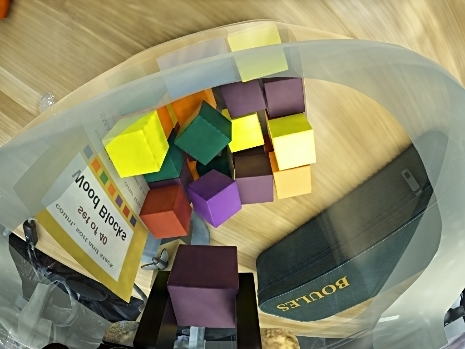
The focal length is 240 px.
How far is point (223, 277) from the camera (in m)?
0.080
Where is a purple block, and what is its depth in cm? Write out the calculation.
Position in the image: (213, 192)
Opposite edges: (202, 175), (229, 218)
Apparent span = sqrt((229 - 202)^2 + (218 - 175)^2) = 51 px
Physical span: about 3.5 cm
Depth = focal length * physical span / apparent span = 240 * 3.5 / 51 = 16.5 cm
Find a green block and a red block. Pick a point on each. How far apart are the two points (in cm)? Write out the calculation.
Green block: at (199, 139), depth: about 13.8 cm
Red block: at (167, 221), depth: about 14.5 cm
Offset in the image plane: about 5.5 cm
Depth offset = 14.5 - 13.8 = 0.7 cm
Total distance = sqrt(offset in the image plane^2 + depth offset^2) = sqrt(5.5^2 + 0.7^2) = 5.5 cm
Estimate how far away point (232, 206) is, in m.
0.162
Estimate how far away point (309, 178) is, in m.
0.156
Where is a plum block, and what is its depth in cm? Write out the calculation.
Position in the image: (249, 185)
Opposite edges: (252, 155), (256, 203)
Apparent span = sqrt((256 - 252)^2 + (203 - 155)^2) = 48 px
Physical span: about 3.4 cm
Depth = focal length * physical span / apparent span = 240 * 3.4 / 48 = 17.0 cm
